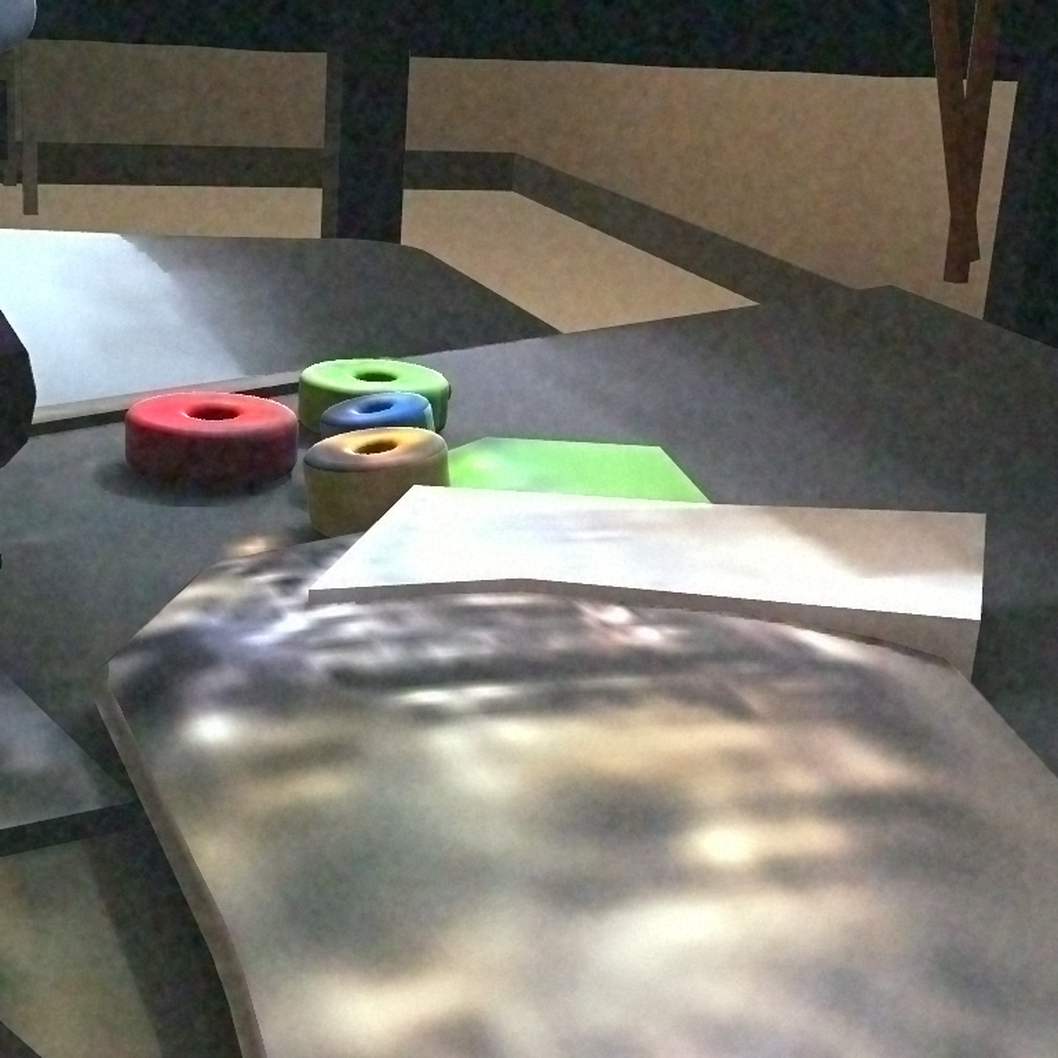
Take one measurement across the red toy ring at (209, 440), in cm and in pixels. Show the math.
Actual size ~ 3.4 cm
Endpoints: (125, 440), (297, 440)
Apparent size = 297 - 125 = 172 px
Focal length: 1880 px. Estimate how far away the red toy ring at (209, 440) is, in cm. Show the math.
Depth = focal length * actual size / apparent size = 1880 * 3.4 / 172 = 37.2 cm
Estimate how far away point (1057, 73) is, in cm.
156.8
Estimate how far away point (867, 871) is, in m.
0.213
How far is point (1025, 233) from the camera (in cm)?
161.3
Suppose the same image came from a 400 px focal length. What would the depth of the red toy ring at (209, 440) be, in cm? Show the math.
Depth = focal length * actual size / apparent size = 400 * 3.4 / 172 = 7.9 cm
